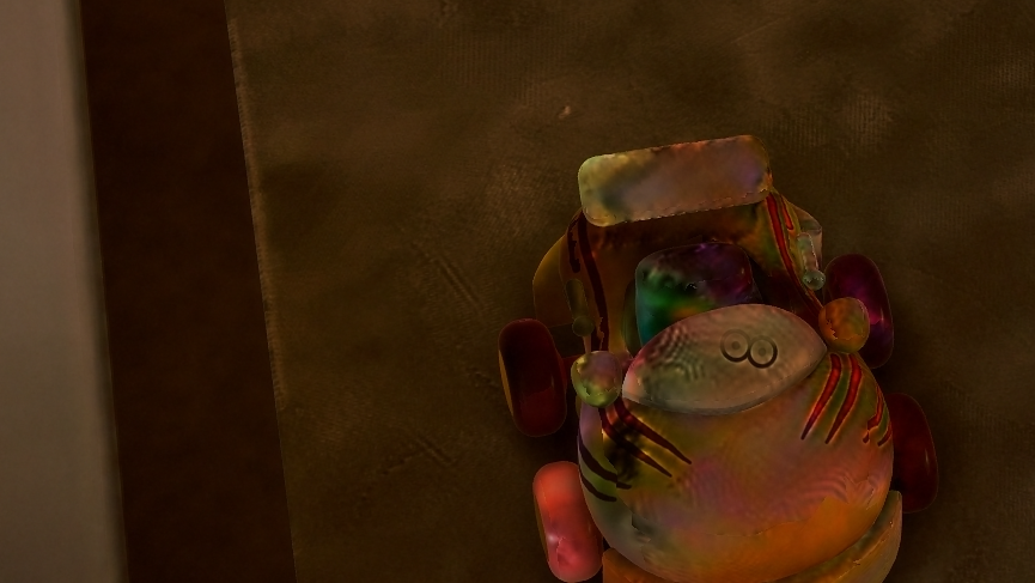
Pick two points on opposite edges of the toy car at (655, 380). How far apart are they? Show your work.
Real size ≈ 10.0 cm
Endpoints: (507, 403), (893, 345)
Size in pixels = √((893 − 507)² + (403 − 345)²) = 390 px
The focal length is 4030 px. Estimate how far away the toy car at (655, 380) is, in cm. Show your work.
Depth = focal length × real size ÷ size in pixels = 4030 × 10.0 ÷ 390 = 103.3 cm
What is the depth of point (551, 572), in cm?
101.5
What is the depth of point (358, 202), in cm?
108.1
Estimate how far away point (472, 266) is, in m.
1.068
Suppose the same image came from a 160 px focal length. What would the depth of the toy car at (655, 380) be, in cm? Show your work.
Depth = focal length × real size ÷ size in pixels = 160 × 10.0 ÷ 390 = 4.1 cm
